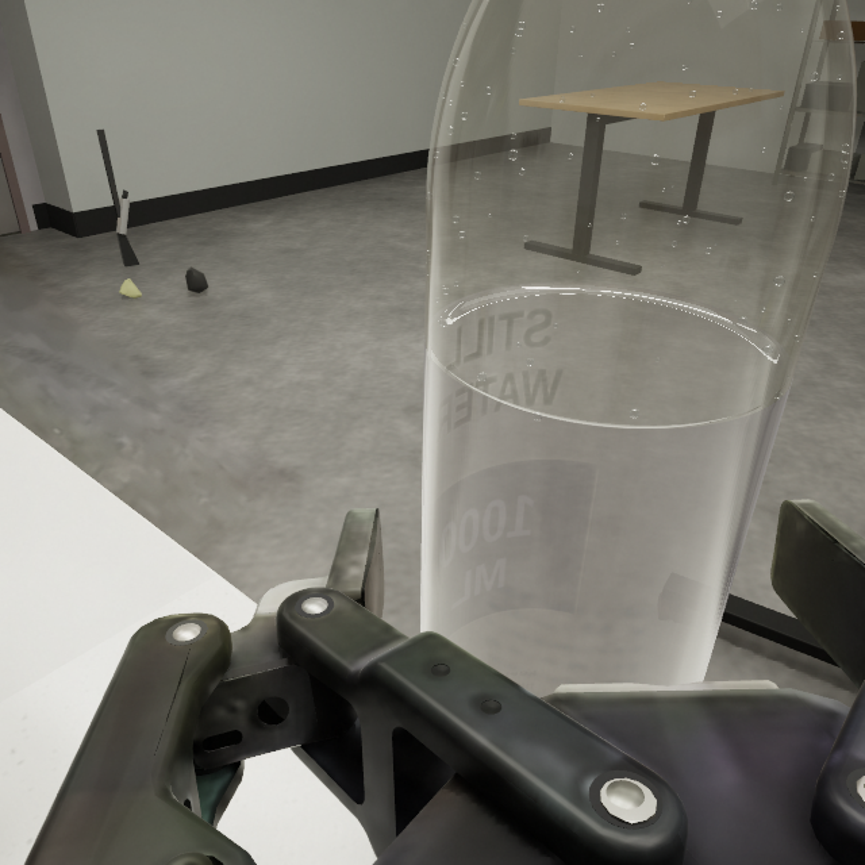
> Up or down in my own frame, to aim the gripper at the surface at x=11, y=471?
It's down in the gripper's frame.
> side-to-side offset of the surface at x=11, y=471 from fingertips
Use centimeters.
It comes to 28.7 cm to the left.
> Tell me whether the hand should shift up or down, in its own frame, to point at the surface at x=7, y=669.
In the tool frame, pointing straight at the surface at x=7, y=669 requires the gripper to move down.
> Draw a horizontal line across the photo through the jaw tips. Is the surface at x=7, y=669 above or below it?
In the photo, the surface at x=7, y=669 is below the jaw tips.
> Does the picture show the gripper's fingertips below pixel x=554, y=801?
Nope.
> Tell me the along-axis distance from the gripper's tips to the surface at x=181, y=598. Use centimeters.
15.3 cm in the pointing direction.
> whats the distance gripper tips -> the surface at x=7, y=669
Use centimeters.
Approximately 26.9 cm.
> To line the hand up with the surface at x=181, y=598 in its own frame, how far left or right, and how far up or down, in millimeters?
Move the gripper 152 mm to the left and 114 mm down.
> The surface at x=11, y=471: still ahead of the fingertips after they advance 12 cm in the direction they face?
yep
